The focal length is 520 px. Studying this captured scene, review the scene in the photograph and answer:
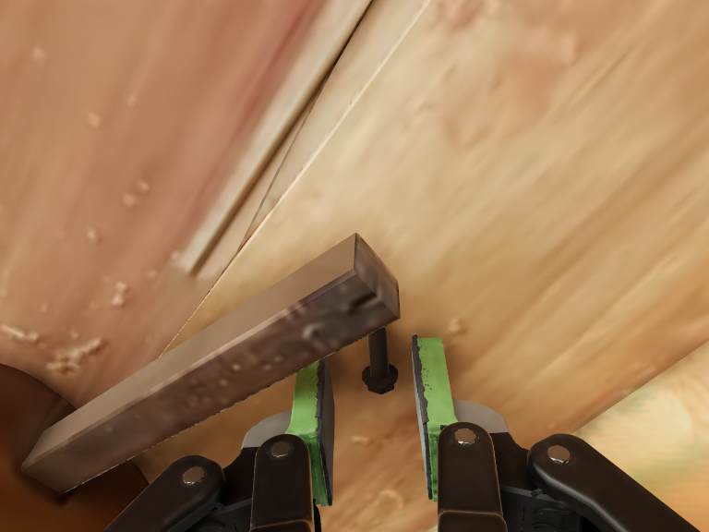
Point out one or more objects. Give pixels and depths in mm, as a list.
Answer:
- black screw (375,373): 153 mm

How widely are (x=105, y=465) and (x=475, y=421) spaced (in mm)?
102

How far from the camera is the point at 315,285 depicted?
107 millimetres

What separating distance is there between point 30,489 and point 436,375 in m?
0.119

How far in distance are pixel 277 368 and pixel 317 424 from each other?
0.055 feet

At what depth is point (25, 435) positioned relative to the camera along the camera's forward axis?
6.01 inches

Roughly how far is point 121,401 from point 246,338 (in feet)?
0.150

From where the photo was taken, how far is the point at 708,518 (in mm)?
130

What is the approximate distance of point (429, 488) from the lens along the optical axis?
127mm

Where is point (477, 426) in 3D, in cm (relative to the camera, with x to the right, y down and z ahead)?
(2.7, 3.5, 11.4)

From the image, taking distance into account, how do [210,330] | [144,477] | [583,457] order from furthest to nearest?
[144,477], [210,330], [583,457]

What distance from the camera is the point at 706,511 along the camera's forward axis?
0.131 m

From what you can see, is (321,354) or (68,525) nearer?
(321,354)

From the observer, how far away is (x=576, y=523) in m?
0.105

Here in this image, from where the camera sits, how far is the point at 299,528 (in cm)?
9.1

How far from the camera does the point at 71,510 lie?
0.154 metres

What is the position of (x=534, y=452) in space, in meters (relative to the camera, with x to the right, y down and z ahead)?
(0.037, 0.038, 0.106)

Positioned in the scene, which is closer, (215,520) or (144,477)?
(215,520)
